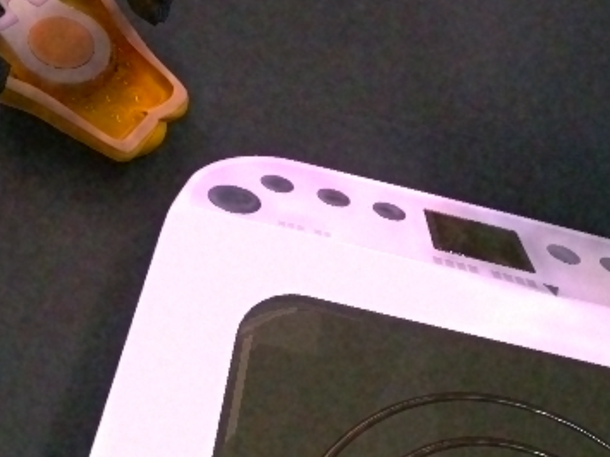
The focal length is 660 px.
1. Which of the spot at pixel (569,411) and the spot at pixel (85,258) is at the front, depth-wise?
spot at pixel (569,411)
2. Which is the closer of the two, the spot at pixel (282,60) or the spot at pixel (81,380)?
spot at pixel (81,380)
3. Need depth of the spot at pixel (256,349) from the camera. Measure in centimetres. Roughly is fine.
13
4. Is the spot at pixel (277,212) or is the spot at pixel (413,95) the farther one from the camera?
spot at pixel (413,95)
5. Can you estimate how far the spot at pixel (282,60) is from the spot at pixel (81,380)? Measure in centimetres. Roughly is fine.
14
